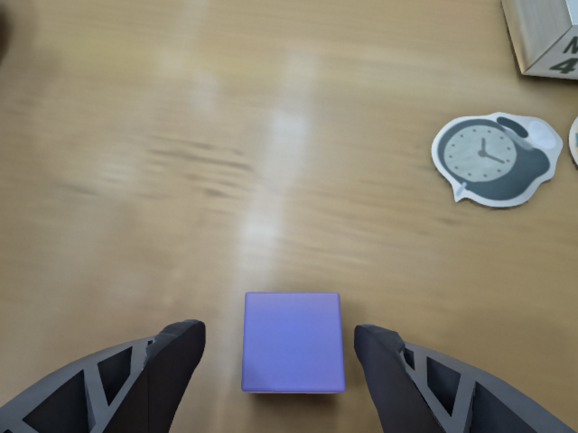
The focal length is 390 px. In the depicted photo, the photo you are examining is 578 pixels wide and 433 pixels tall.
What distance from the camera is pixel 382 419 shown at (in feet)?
0.310

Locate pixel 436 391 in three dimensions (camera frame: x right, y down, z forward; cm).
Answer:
(3.2, 3.8, 8.6)

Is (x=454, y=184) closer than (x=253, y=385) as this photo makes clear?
No

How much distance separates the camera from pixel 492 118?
18.7 centimetres

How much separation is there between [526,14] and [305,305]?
0.188 m

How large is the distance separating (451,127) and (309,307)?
11.6 cm

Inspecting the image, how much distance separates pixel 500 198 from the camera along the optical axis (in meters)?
0.169

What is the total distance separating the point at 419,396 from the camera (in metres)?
0.071

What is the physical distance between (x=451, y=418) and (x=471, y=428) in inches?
0.68

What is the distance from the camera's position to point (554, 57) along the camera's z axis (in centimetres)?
18.4

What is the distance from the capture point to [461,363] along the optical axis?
8.5 cm

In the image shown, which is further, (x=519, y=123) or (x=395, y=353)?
(x=519, y=123)

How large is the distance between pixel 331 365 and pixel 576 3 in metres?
0.188

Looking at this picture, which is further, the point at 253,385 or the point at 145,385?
the point at 253,385

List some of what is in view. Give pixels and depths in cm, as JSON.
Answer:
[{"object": "purple cube", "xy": [303, 351], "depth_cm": 11.5}, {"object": "alarm clock sticker", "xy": [509, 148], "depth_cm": 18.0}]

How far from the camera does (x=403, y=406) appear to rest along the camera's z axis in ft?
0.260

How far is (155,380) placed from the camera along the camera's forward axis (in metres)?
0.082

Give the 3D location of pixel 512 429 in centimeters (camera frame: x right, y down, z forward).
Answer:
(3.7, 3.6, 6.7)
